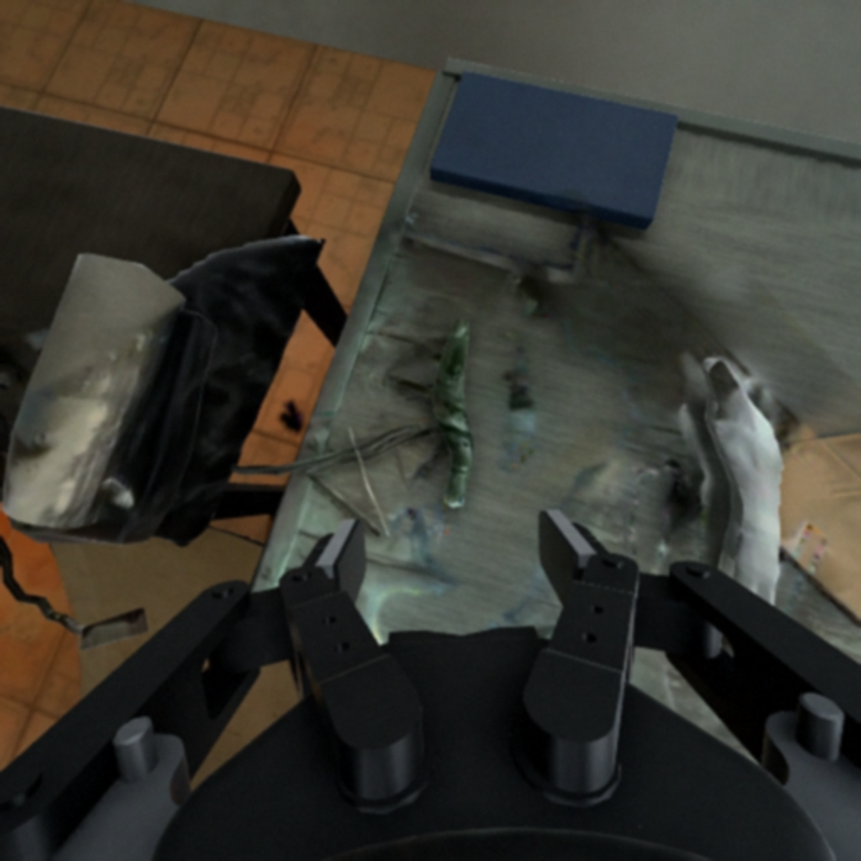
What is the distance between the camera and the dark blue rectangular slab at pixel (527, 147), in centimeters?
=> The dark blue rectangular slab at pixel (527, 147) sits about 32.2 cm away.
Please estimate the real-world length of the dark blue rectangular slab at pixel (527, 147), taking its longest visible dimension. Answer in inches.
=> Somewhere around 7.0 in.
